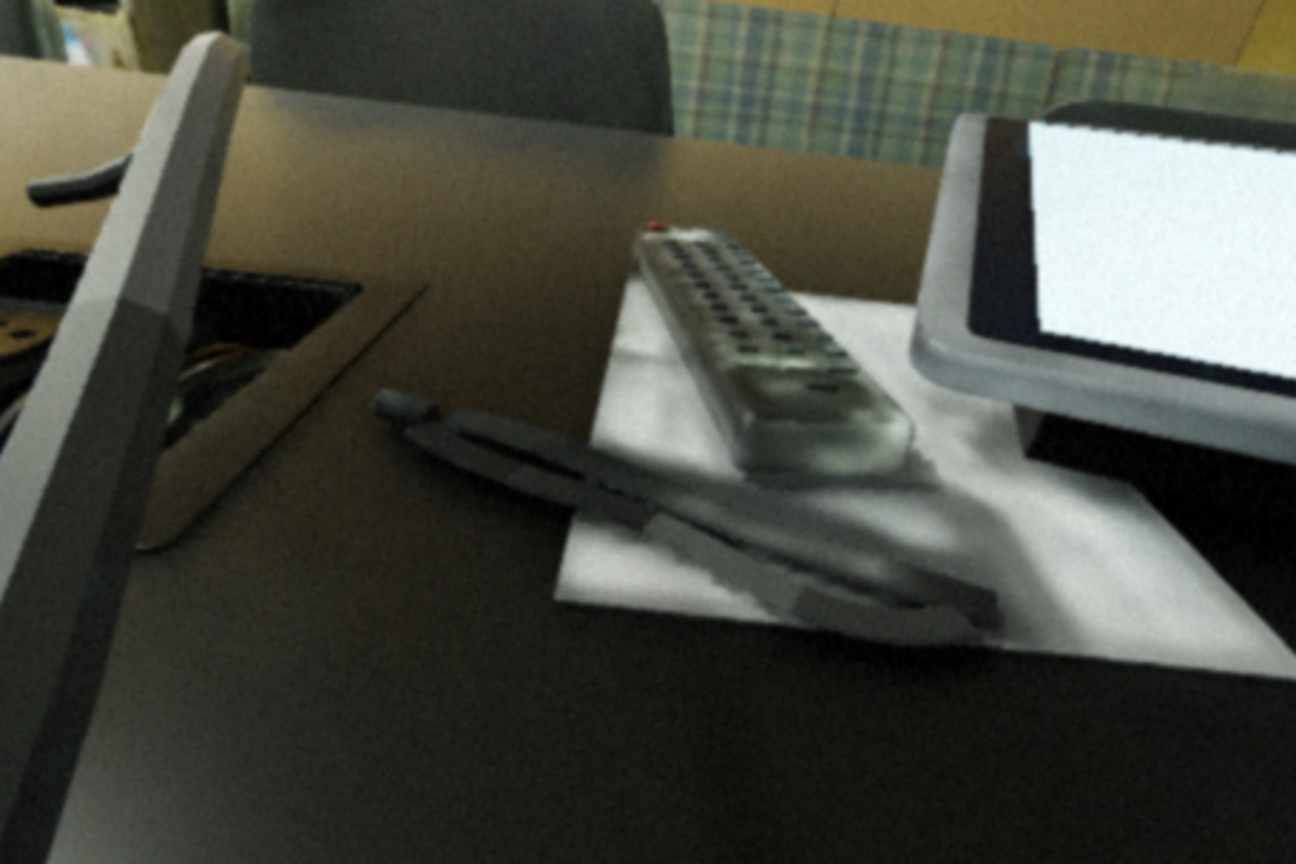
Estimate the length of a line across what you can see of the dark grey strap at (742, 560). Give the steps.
True span: about 13.6 cm
Edge pixels: (375, 414), (954, 645)
Span in pixels = sqrt((954 - 375)^2 + (645 - 414)^2) = 623 px
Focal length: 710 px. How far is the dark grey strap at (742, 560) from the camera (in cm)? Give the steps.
Distance = focal length * true span / span in pixels = 710 * 13.6 / 623 = 15.5 cm
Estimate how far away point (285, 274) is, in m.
0.26
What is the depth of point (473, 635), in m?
0.12
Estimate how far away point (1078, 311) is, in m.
0.17
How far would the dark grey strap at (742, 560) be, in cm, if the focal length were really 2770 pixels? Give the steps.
Distance = focal length * true span / span in pixels = 2770 * 13.6 / 623 = 60.5 cm
